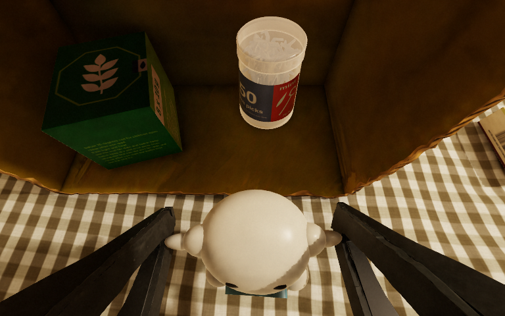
Q: In a straight line, how far is the floss pick jar near (260, 66) from the fingertips?
A: My estimate: 118 mm.
Q: In a straight line, how far is the green box near (98, 106) from the fingertips?
A: My estimate: 144 mm.
